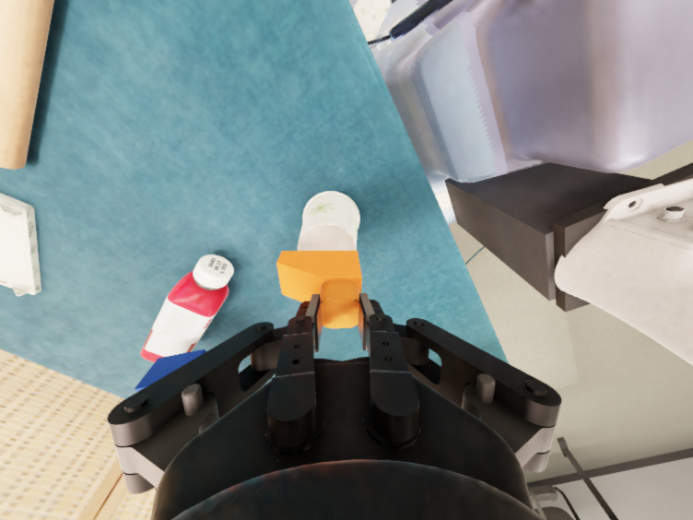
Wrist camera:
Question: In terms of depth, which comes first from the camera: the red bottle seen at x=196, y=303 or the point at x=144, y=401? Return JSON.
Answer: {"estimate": "point at x=144, y=401"}

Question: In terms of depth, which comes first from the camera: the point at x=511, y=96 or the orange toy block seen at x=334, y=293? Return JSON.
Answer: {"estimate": "orange toy block seen at x=334, y=293"}

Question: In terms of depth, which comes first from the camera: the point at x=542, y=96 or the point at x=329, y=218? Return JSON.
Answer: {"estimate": "point at x=329, y=218"}

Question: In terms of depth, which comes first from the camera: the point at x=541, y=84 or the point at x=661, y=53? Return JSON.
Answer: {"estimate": "point at x=661, y=53"}

